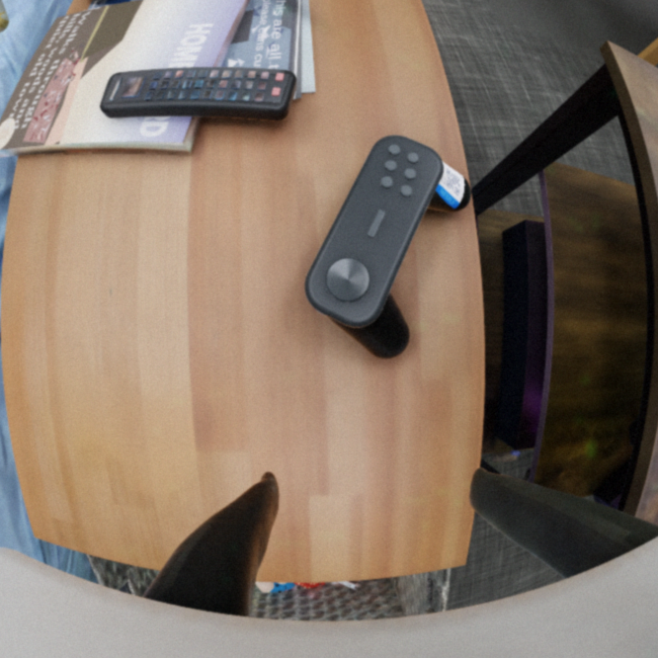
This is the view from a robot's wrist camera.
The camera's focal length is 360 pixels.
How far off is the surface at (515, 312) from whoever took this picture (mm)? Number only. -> 566
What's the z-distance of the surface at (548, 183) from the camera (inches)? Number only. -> 14.9
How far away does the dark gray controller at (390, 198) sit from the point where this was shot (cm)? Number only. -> 22.0
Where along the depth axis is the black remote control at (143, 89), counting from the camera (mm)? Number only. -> 220
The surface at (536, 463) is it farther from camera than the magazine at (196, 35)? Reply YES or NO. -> YES
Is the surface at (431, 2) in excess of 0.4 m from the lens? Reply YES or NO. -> YES
